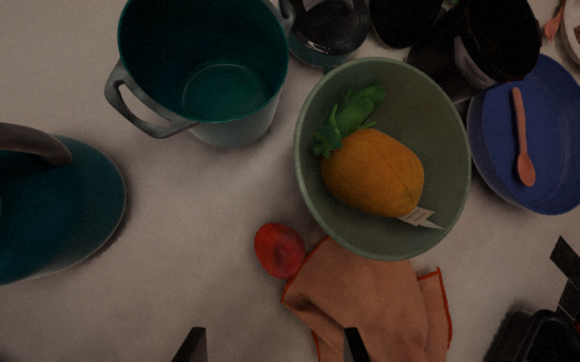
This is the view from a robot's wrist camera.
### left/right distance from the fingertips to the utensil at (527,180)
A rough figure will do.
39 centimeters to the right.

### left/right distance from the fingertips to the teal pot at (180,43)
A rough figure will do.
10 centimeters to the left.

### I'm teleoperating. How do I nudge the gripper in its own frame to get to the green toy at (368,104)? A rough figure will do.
7 centimeters to the right; 14 centimeters up; 6 centimeters forward.

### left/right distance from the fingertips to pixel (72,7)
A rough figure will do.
22 centimeters to the left.

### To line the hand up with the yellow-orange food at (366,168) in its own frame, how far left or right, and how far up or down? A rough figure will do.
7 centimeters to the right; 9 centimeters up.

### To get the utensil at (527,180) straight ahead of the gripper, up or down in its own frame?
Up.

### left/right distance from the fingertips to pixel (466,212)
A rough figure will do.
28 centimeters to the right.

